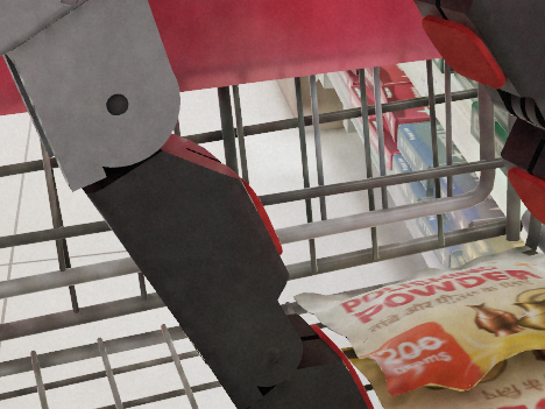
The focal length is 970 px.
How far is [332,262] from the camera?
47.4 cm

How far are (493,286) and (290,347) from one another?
14.3cm

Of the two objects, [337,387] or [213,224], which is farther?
[337,387]

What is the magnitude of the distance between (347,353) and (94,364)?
2.549 feet

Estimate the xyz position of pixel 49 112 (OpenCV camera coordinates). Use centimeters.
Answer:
(-5.7, -2.4, 25.4)

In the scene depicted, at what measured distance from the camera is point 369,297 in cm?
43.9

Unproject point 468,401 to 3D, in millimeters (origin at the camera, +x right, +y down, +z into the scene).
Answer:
(74, 74, 365)

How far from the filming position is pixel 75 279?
421 mm

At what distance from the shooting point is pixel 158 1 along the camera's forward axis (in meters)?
0.400

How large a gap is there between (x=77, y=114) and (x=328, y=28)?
18.8 cm

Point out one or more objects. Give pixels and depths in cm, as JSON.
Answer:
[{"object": "shopping cart", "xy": [231, 39], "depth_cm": 41.1}]

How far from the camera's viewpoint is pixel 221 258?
0.940ft

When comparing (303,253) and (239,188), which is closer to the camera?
(239,188)

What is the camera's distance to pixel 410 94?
1.103 meters

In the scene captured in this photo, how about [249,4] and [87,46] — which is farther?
[249,4]

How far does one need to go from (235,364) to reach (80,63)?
0.343 ft

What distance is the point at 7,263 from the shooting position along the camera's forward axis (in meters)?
1.332

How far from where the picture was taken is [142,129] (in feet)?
0.868
